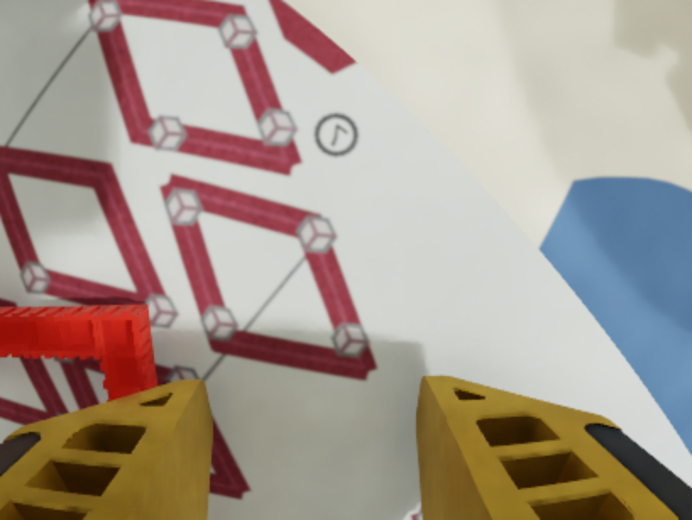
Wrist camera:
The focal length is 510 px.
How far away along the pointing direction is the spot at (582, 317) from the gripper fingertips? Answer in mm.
9
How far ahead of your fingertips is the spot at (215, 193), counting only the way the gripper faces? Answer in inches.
0.7
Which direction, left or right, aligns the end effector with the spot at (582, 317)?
right
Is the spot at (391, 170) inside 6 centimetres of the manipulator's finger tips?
Yes.
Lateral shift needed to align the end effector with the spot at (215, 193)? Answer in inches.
left 0.7
